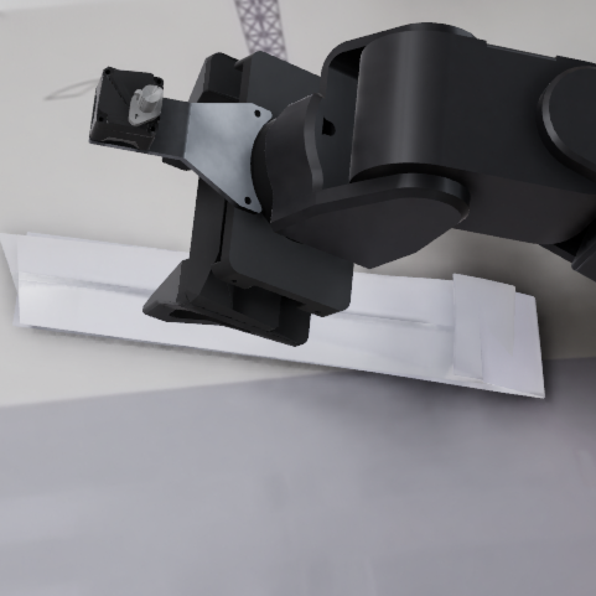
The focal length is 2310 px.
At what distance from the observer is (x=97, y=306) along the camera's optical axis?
1106mm

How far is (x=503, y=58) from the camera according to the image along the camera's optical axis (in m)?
0.907

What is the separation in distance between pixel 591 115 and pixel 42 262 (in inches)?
12.77

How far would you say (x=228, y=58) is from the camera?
1.010 meters

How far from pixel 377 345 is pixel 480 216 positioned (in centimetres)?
19.7

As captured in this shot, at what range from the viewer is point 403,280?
112.7cm

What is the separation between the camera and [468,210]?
0.906 metres

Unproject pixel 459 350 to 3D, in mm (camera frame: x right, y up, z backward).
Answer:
(77, -25, -1108)

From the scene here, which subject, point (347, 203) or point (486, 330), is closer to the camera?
point (347, 203)

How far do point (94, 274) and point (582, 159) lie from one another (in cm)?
30.7

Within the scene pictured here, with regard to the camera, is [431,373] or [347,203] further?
[431,373]

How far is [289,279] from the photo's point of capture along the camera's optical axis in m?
0.965

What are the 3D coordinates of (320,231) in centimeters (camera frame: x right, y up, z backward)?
(0.9, 2.7, -93.4)

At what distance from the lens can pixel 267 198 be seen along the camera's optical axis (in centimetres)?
95.8

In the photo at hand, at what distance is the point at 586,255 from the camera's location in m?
0.936

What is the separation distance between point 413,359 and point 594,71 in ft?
0.817
